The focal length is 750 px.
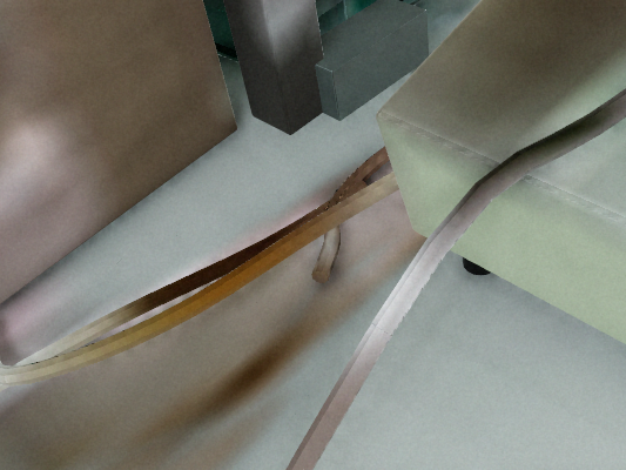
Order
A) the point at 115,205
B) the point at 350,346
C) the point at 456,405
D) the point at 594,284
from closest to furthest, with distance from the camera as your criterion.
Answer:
the point at 594,284
the point at 456,405
the point at 350,346
the point at 115,205

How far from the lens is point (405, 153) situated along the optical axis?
0.31 meters

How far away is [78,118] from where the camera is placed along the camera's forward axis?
0.41 m

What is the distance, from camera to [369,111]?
495mm

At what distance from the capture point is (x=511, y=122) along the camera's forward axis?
27.9cm

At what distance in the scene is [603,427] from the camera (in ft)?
1.03

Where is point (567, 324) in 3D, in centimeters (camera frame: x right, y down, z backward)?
(12.0, 4.2, -35.3)

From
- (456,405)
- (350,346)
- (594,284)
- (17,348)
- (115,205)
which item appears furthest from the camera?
(115,205)

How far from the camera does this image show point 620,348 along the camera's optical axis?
0.34 metres

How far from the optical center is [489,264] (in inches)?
13.23

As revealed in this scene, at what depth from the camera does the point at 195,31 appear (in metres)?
0.44

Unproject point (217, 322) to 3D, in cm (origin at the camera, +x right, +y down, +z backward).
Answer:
(-4.9, 4.5, -38.6)

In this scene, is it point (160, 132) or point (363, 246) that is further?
point (160, 132)

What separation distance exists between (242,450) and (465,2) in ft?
1.29

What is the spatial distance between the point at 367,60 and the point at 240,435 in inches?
10.15

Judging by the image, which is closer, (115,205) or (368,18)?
(115,205)

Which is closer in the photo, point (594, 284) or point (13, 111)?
point (594, 284)

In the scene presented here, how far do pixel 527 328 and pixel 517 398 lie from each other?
39mm

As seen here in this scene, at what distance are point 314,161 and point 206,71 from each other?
0.09 metres

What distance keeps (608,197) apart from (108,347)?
225mm

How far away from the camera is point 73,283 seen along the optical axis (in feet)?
1.38

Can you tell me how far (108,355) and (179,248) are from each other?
0.10 m

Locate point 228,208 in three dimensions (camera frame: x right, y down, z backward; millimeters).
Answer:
(-50, -16, -447)
